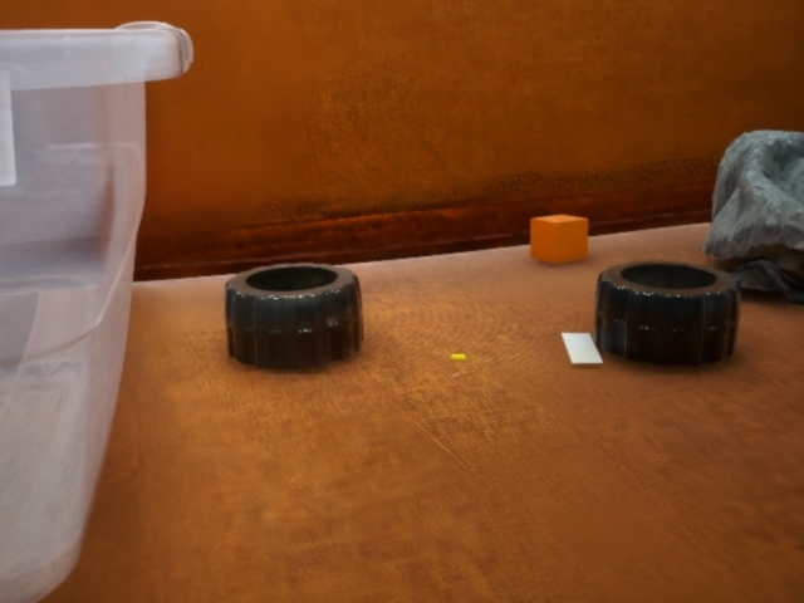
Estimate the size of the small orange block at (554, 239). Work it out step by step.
Physical size ≈ 3.5 cm
Edge pixels: (530, 239), (587, 239)
Size in pixels = 587 - 530 = 57 px
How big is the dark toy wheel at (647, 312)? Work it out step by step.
Physical size ≈ 5.9 cm
Edge pixels: (594, 309), (739, 318)
Size in pixels = √((739 - 594)² + (318 - 309)²) = 145 px
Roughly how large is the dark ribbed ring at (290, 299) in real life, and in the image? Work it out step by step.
Physical size ≈ 5.9 cm
Edge pixels: (224, 320), (361, 312)
Size in pixels = √((361 - 224)² + (320 - 312)²) = 137 px
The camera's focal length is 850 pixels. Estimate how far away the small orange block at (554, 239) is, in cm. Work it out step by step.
Depth = focal length × physical size / size in pixels = 850 × 3.5 / 57 = 52.2 cm
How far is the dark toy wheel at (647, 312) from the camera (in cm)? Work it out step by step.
Depth = focal length × physical size / size in pixels = 850 × 5.9 / 145 = 34.6 cm
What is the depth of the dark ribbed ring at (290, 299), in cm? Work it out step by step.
Depth = focal length × physical size / size in pixels = 850 × 5.9 / 137 = 36.6 cm
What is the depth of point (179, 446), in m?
0.299
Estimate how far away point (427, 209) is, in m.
0.567
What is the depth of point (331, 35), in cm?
53.3
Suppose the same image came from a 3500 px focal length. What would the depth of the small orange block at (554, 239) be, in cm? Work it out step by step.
Depth = focal length × physical size / size in pixels = 3500 × 3.5 / 57 = 214.9 cm
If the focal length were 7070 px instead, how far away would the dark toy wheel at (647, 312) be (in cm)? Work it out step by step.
Depth = focal length × physical size / size in pixels = 7070 × 5.9 / 145 = 287.7 cm
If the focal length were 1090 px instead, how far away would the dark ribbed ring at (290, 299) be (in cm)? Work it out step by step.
Depth = focal length × physical size / size in pixels = 1090 × 5.9 / 137 = 46.9 cm
